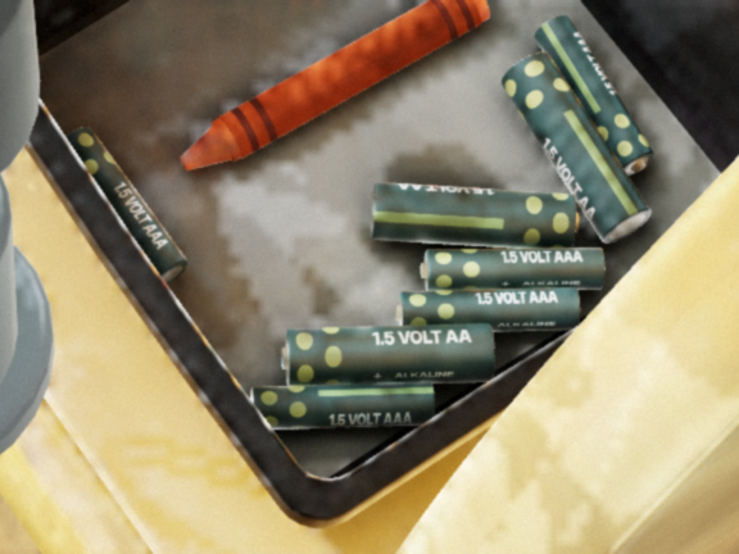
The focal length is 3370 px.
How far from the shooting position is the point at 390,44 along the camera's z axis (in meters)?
0.841

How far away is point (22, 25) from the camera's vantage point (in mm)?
315

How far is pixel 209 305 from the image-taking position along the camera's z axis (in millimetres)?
817

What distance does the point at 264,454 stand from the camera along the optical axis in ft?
2.471

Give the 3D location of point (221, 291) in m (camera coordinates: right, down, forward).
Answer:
(-0.036, 0.004, 0.819)

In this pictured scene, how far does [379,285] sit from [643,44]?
9.5cm

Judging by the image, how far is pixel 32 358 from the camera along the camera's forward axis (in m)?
0.392

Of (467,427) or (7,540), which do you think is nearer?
(467,427)

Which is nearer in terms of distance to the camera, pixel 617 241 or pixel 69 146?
pixel 69 146

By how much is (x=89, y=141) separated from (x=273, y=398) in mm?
80

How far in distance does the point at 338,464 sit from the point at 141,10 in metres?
0.130

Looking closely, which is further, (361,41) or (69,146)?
(361,41)

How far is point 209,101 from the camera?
83.9 cm

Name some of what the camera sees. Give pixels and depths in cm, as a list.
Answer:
- small battery (386,408): 80.0 cm
- red crayon (388,40): 84.1 cm
- large battery (572,157): 82.8 cm

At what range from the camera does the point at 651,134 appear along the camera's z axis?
0.846 m

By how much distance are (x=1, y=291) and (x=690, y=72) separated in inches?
19.23

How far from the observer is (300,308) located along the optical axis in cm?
81.9

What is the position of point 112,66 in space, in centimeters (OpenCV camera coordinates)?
(-6.4, -5.3, 84.0)
